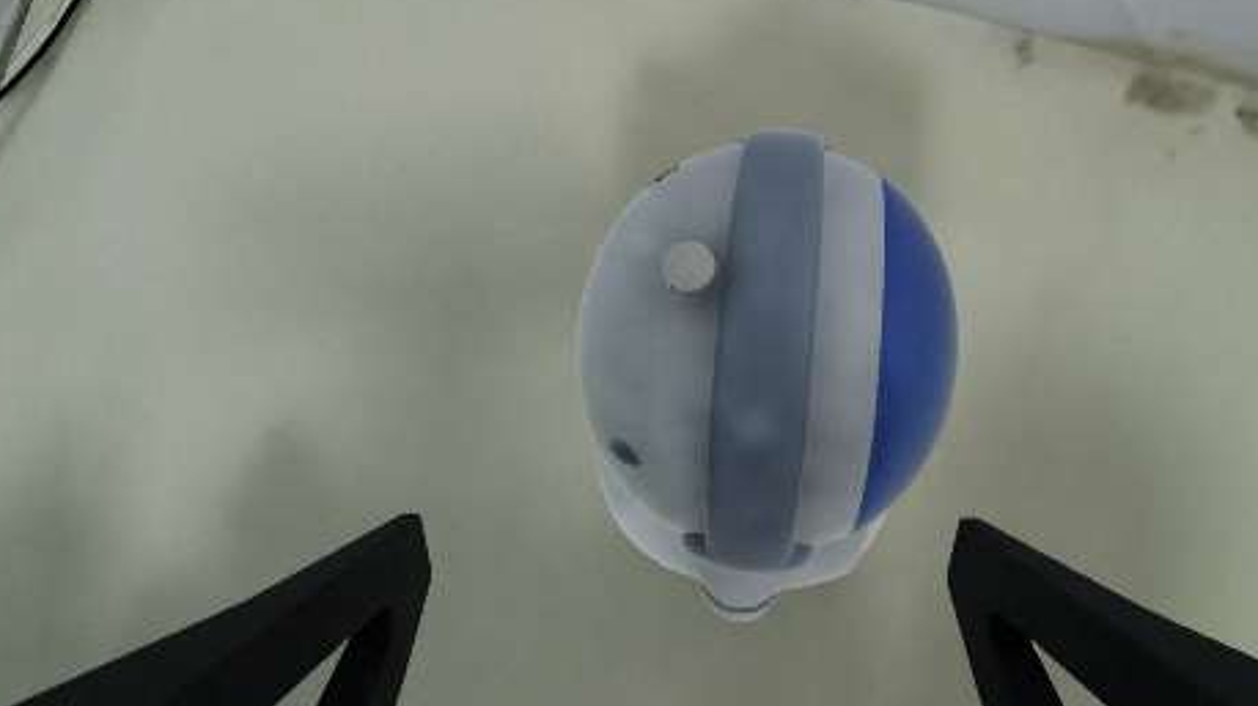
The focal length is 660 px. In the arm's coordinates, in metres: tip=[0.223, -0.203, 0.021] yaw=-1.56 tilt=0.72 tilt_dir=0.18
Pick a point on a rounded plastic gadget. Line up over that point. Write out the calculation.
Rounded plastic gadget: at (740, 363)
Going straight down, the gripper lands at: (705, 540)
Error right in the image ≈ 0.009 m
Error up in the image ≈ 0.031 m
Image right, in the arm's axes = (cos(yaw), sin(yaw)) = (cos(-1.56), sin(-1.56)) = (0.011, -1.000)
Image up, in the arm's axes = (-sin(yaw), cos(yaw)) = (1.000, 0.011)
Move = error right × image right + error up × image up = 0.009 × (0.011, -1.000) + 0.031 × (1.000, 0.011) = (0.031, -0.009) m
New position = tip + move = (0.223, -0.203) + (0.031, -0.009) = (0.254, -0.212) m
Length of the move = √(0.031² + (-0.009)²) = 0.032 m
Lined up to begin with (within 0.02 m)? 0.032 ≥ 0.02, so no
